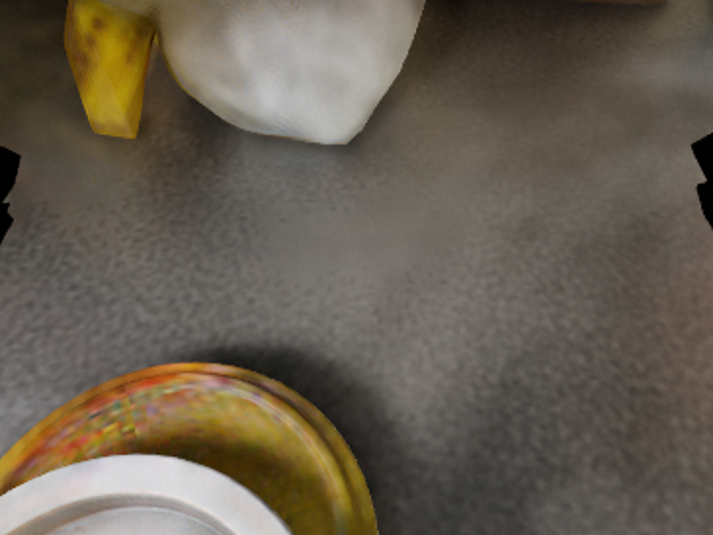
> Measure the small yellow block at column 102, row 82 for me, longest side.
Roughly 5.6 centimeters at its longest.
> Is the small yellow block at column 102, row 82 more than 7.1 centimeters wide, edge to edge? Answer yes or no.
no
